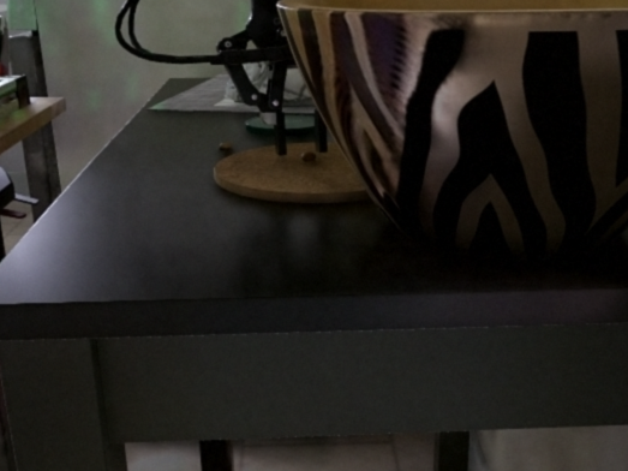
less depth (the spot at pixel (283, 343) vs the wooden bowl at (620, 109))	The wooden bowl at (620, 109).
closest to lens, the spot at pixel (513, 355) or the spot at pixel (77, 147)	The spot at pixel (513, 355).
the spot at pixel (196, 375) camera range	51 centimeters.
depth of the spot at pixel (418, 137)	46 centimeters.
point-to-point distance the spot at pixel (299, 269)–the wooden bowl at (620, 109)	20 centimeters.
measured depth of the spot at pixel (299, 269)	51 centimeters.
